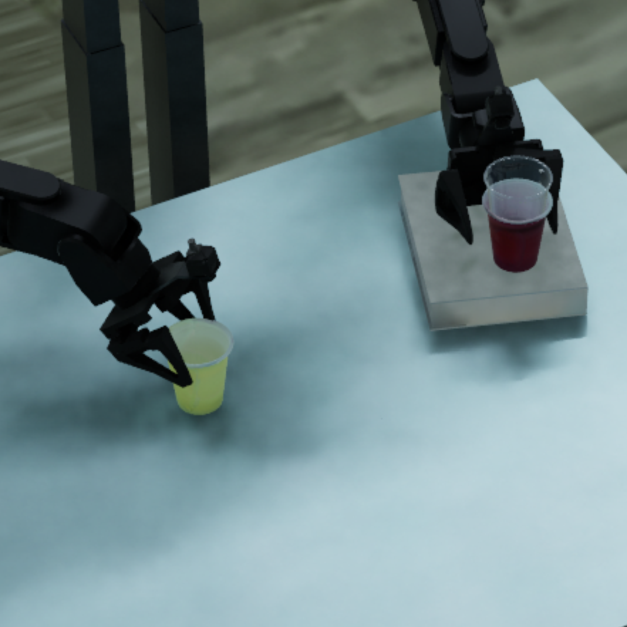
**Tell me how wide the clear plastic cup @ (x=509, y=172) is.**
Something like 0.06 m.

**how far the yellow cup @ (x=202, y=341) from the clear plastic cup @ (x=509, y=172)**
That's roughly 0.38 m.

